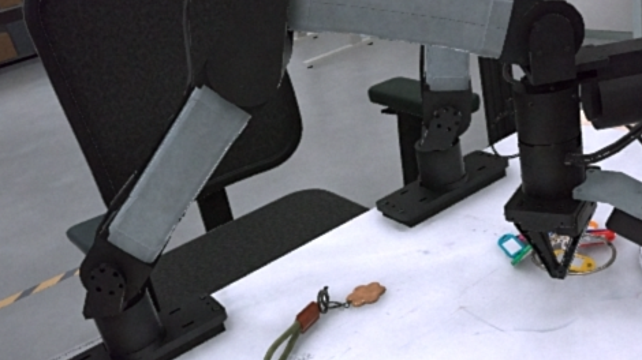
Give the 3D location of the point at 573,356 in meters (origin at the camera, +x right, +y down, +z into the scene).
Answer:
(0.230, 0.162, 0.612)

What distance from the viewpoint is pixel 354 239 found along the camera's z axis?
2.978ft

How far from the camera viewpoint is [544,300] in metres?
0.696

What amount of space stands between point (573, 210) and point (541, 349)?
0.450 feet

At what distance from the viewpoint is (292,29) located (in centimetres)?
57.2

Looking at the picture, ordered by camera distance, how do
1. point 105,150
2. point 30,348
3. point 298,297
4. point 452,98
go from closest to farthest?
point 298,297 → point 452,98 → point 105,150 → point 30,348

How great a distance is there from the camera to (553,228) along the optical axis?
0.607 m

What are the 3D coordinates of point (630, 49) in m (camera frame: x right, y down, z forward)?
(0.262, -0.111, 0.576)

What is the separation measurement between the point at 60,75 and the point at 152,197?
0.741 meters

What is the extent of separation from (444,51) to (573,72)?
0.306 metres

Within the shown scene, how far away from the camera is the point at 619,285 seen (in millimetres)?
690

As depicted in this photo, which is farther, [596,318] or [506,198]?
[506,198]

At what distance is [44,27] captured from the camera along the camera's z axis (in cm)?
128.5

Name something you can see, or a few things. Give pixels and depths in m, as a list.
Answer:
- keychain (372,293): 0.769 m

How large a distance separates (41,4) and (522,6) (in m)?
1.015

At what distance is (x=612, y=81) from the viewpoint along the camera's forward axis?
58.1 centimetres

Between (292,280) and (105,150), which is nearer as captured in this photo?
(292,280)

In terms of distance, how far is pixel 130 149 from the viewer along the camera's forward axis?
1.384 m
